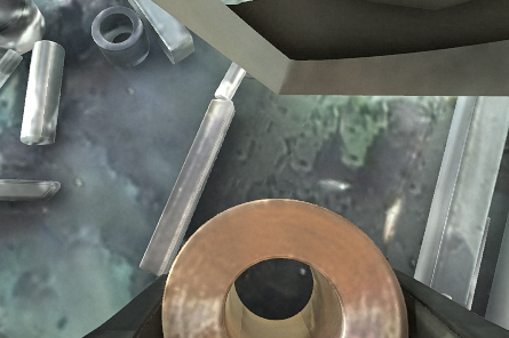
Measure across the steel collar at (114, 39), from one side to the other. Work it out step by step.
Physical size ≈ 1.8 cm
Opposite edges: (99, 47), (142, 26)
Apparent size = √((142 − 99)² + (47 − 26)²) = 48 px
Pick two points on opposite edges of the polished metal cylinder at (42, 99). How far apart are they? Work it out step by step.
Physical size ≈ 4.1 cm
Opposite edges: (36, 144), (50, 41)
Apparent size = √((50 − 36)² + (144 − 41)²) = 104 px
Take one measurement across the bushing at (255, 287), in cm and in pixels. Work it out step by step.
Physical size ≈ 5.1 cm
Opposite edges: (164, 287), (400, 287)
Apparent size = 400 − 164 = 236 px
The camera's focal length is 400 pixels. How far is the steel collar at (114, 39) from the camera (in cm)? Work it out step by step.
Distance = focal length × physical size ÷ apparent size = 400 × 1.8 ÷ 48 = 15.0 cm
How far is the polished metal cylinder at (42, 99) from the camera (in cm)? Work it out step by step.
Distance = focal length × physical size ÷ apparent size = 400 × 4.1 ÷ 104 = 15.8 cm
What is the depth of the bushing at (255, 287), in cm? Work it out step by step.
Distance = focal length × physical size ÷ apparent size = 400 × 5.1 ÷ 236 = 8.6 cm
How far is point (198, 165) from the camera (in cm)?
14.1
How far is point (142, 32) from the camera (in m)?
0.155
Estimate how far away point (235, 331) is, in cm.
9.7
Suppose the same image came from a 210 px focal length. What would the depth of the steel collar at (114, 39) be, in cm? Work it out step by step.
Distance = focal length × physical size ÷ apparent size = 210 × 1.8 ÷ 48 = 7.9 cm
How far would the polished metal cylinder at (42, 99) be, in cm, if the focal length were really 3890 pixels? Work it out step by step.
Distance = focal length × physical size ÷ apparent size = 3890 × 4.1 ÷ 104 = 153.4 cm
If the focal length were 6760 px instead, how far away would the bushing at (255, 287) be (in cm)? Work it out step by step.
Distance = focal length × physical size ÷ apparent size = 6760 × 5.1 ÷ 236 = 146.1 cm
